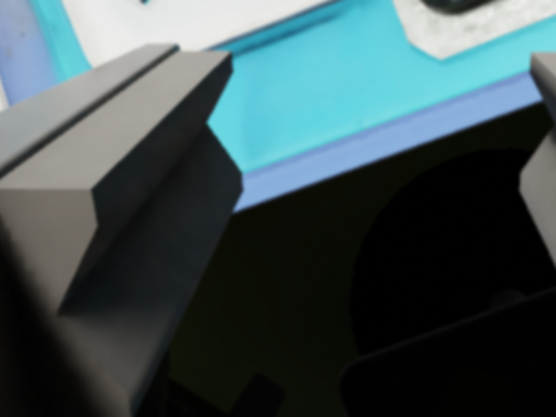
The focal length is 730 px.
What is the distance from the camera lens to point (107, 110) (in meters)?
0.078

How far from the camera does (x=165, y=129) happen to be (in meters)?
0.075

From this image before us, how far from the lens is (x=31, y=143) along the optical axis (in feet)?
0.213

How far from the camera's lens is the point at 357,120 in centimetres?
19.8

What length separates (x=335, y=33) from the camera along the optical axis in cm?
19.8

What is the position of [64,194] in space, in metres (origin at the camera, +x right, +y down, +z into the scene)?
(-0.015, -0.001, 0.057)

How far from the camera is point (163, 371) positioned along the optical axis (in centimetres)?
43.1

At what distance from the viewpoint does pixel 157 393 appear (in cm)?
42.1

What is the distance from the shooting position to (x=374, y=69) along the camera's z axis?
0.197 m

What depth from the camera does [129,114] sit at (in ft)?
0.250
